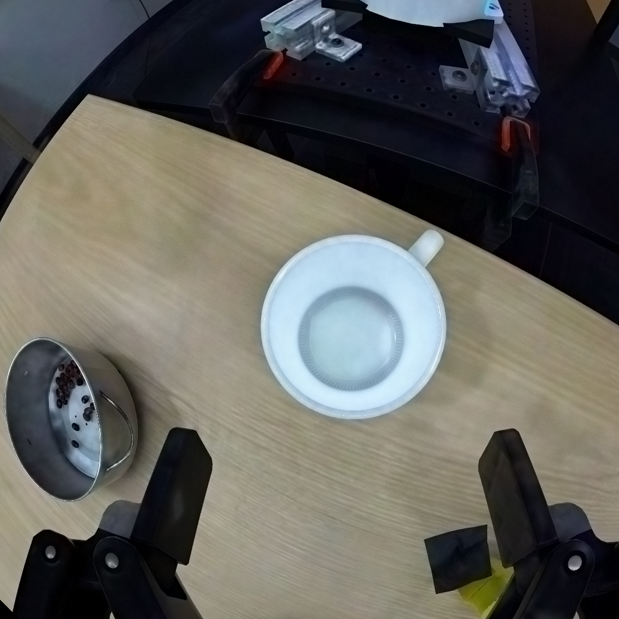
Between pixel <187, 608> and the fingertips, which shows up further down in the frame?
pixel <187, 608>

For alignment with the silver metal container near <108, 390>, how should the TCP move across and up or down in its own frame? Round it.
left: 16 centimetres / down: 7 centimetres

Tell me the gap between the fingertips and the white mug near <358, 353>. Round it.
approximately 12 centimetres

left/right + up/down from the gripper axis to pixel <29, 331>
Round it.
left: 31 centimetres / down: 7 centimetres

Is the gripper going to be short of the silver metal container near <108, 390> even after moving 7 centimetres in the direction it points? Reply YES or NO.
NO

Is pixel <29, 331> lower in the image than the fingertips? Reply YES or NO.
NO

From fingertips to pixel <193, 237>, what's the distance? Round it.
approximately 20 centimetres

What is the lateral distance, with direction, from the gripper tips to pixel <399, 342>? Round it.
right: 4 centimetres

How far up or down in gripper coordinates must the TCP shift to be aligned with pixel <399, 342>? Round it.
down: 5 centimetres

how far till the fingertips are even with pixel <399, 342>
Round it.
approximately 10 centimetres

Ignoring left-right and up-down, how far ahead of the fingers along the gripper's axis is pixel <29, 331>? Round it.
approximately 10 centimetres

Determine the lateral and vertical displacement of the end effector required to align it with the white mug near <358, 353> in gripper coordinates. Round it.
right: 1 centimetre and down: 6 centimetres

